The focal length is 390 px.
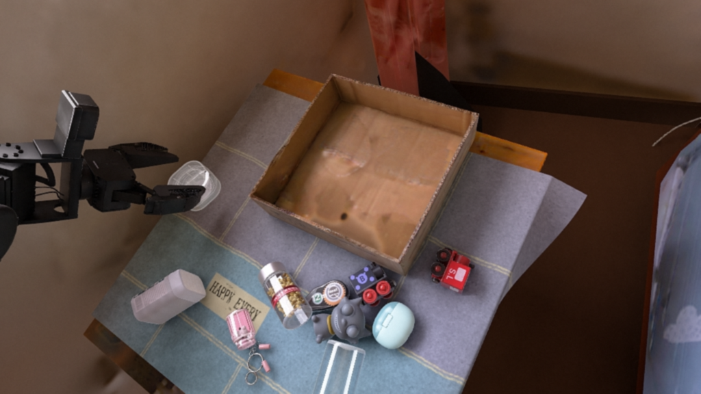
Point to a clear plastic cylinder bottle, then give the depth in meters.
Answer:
(347,362), 0.469 meters

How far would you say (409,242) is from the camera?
48.6cm

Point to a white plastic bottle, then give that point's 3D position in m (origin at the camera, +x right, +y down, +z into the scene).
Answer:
(143, 304), at (-0.296, 0.153, 0.551)

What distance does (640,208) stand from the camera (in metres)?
1.033

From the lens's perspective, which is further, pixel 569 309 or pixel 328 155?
pixel 569 309

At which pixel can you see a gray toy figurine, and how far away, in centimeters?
(352,317), 50.0 centimeters

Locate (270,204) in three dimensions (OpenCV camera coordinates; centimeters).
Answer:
(-11.4, 1.1, 55.3)

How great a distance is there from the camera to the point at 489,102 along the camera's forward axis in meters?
1.250

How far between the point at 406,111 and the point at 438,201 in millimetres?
173

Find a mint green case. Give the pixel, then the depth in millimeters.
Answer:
(393, 317), 501 millimeters

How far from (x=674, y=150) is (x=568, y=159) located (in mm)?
270

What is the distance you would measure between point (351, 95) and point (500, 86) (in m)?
0.711

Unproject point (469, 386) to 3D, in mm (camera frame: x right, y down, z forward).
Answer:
(295, 469, 955)

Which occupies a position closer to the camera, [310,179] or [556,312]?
[310,179]

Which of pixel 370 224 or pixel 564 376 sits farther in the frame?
pixel 564 376

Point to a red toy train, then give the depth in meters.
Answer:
(449, 278), 0.502 meters

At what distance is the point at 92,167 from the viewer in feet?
1.698

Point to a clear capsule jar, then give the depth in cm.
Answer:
(291, 306), 50.4 cm

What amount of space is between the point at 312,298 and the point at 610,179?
97.0 centimetres

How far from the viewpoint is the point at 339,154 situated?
25.04 inches

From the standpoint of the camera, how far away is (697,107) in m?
1.021

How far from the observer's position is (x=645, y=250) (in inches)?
38.93

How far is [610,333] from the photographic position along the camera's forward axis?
3.061 feet
